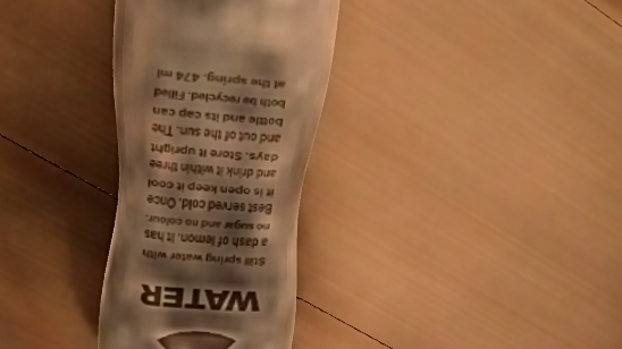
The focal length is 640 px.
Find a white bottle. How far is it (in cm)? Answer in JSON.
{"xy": [198, 27], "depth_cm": 15.5}
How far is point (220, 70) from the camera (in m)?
0.158
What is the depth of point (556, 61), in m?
0.225
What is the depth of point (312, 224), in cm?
23.1
